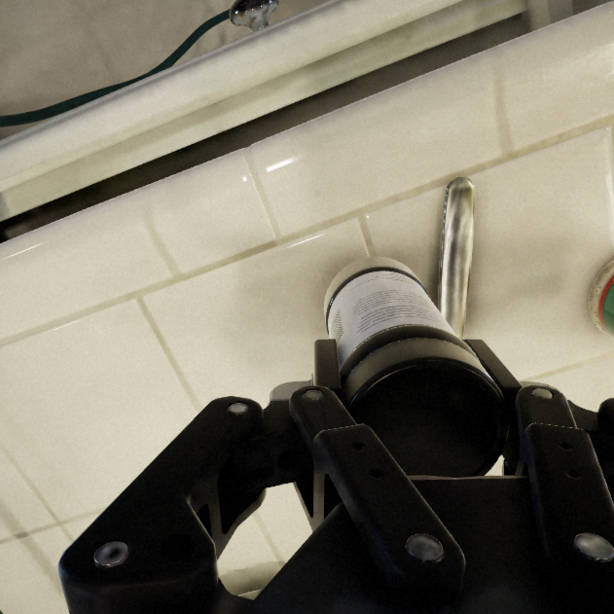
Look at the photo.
Find how much the silver fork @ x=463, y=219 is above or below the end effector axis, per the wrist camera. Answer in inches.
up by 1.4
How far across, left or right, is the silver fork from the jaws in inches?
right by 1.5
